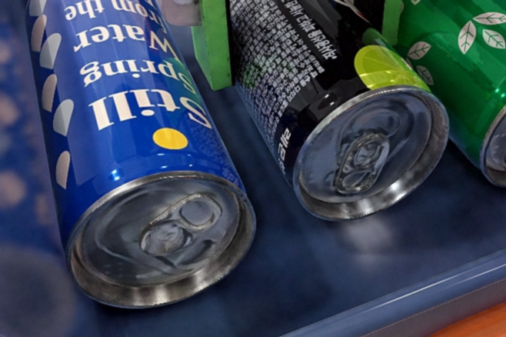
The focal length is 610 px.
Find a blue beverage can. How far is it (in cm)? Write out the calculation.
Location: (126, 218)
Opposite edges: (47, 161), (218, 132)
Apparent size = √((218 − 47)² + (161 − 132)²) = 173 px
Actual size ≈ 4.9 cm
Distance = focal length × actual size / apparent size = 610 × 4.9 / 173 = 17.3 cm
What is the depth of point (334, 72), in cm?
17.4
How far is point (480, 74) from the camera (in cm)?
19.3
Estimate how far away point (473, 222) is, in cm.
20.6
